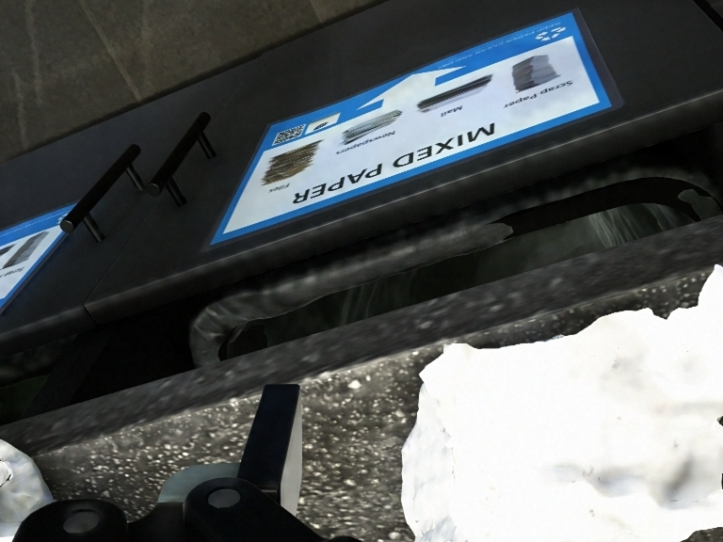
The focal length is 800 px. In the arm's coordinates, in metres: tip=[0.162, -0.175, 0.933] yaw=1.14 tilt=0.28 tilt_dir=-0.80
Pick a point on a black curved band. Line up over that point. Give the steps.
Black curved band: at (649, 188)
Spot straight below the gripper: above the picture
Error right in the picture ≈ 0.114 m
Error up in the picture ≈ -0.102 m
Picture right, in the arm's axes = (cos(yaw), sin(yaw)) = (cos(1.14), sin(1.14)) = (0.418, 0.909)
Picture up, in the arm's axes = (-sin(yaw), cos(yaw)) = (-0.909, 0.418)
Move = error right × picture right + error up × picture up = 0.114 × (0.418, 0.909) + (-0.102) × (-0.909, 0.418) = (0.140, 0.061) m
Goal = tip + move = (0.162, -0.175) + (0.140, 0.061) = (0.302, -0.114) m
Length of the move = √(0.140² + 0.061²) = 0.153 m
Lined up already (within 0.02 m)? 0.153 ≥ 0.02, so no
